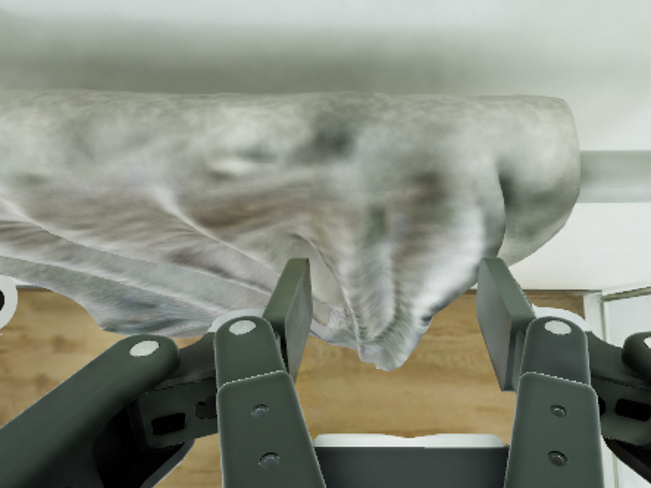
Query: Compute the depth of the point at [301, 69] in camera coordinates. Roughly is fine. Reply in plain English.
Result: The point at [301, 69] lies at roughly 20 cm from the camera.
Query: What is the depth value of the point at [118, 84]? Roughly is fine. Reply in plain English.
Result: The estimated depth of the point at [118, 84] from the camera is 23 cm.
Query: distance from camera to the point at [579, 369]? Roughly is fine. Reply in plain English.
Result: The point at [579, 369] appears at a camera distance of 8 cm.
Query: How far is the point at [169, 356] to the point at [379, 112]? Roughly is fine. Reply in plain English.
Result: The vector from the point at [169, 356] to the point at [379, 112] has a length of 9 cm.
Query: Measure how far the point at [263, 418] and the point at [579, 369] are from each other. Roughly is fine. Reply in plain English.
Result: The distance of the point at [263, 418] from the point at [579, 369] is about 6 cm.
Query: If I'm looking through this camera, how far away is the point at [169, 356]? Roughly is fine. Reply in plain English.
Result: The point at [169, 356] has a depth from the camera of 9 cm.
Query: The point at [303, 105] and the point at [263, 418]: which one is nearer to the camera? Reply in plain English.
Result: Comparing the point at [303, 105] and the point at [263, 418], the smaller distance from the camera belongs to the point at [263, 418].
